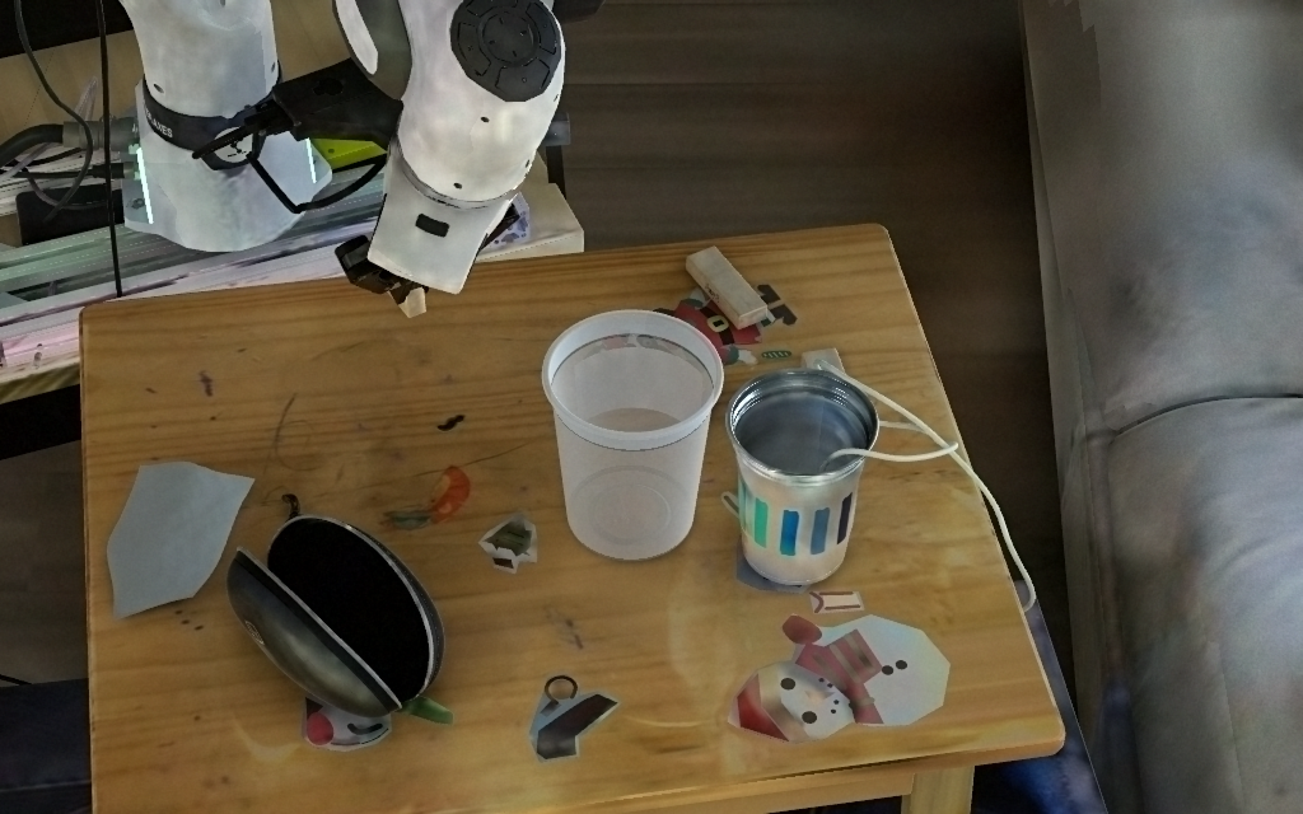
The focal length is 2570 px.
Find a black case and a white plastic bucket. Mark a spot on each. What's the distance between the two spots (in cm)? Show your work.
Black case: at (351, 623), depth ≈ 167.1 cm
White plastic bucket: at (648, 462), depth ≈ 163.6 cm
Gap across the image ≈ 22.0 cm
Depth gap = 167.1 - 163.6 = 3.5 cm
Distance = sqrt(gap across the image^2 + depth gap^2) = sqrt(22.0^2 + 3.5^2) = 22.3 cm
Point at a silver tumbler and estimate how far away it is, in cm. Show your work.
Pixel: (767, 438)
Edge pixels: (794, 367), (823, 578)
Span in pixels = sqrt((823 - 794)^2 + (578 - 367)^2) = 213 px
True span ≈ 14.3 cm
Distance from the camera = focal length * true span / span in pixels = 2570 * 14.3 / 213 = 172.5 cm
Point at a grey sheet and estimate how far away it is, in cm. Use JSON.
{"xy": [168, 546], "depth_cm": 169.7}
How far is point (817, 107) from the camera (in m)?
3.54
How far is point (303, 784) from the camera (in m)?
1.59
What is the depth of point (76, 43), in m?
2.51
